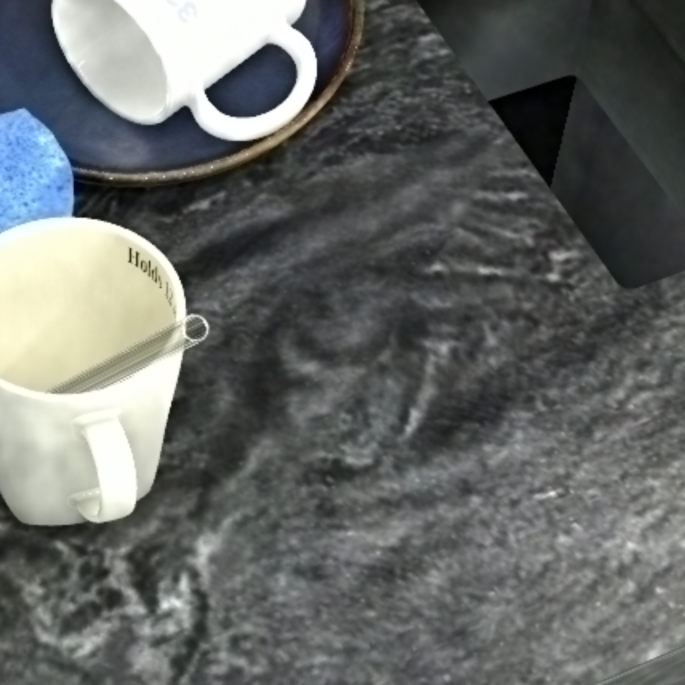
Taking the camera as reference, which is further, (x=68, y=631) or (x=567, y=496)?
(x=567, y=496)

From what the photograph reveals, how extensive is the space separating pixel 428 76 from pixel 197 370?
8.65 inches

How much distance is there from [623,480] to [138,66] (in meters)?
0.32

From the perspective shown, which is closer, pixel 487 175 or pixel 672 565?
pixel 672 565

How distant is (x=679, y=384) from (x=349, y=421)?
0.15m

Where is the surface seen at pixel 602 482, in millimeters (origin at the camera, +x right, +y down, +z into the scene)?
(114, 61, 998)

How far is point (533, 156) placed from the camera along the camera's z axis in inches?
63.32

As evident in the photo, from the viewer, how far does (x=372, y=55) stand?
1146 millimetres

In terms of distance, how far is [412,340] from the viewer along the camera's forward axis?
3.404ft

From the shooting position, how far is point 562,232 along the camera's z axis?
1.08 meters

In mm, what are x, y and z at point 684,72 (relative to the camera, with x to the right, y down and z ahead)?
(188, -148, 1246)

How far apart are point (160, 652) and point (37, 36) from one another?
0.35 m

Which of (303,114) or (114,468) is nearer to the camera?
(114,468)

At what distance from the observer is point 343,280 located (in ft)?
3.46

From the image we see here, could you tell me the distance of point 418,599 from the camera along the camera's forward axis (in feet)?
3.13

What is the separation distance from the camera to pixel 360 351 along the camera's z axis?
1.03m

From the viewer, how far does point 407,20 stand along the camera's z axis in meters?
1.16
